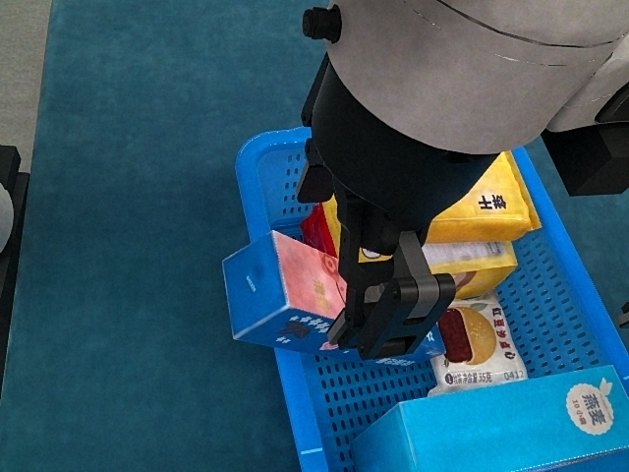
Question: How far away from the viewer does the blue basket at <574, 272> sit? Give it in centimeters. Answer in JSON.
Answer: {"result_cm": 48.0}

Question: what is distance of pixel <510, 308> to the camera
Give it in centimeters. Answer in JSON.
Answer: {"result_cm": 54.1}

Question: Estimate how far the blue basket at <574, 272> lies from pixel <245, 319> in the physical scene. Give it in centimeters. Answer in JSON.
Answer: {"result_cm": 28.7}

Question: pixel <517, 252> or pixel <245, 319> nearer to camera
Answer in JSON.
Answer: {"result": "pixel <245, 319>"}

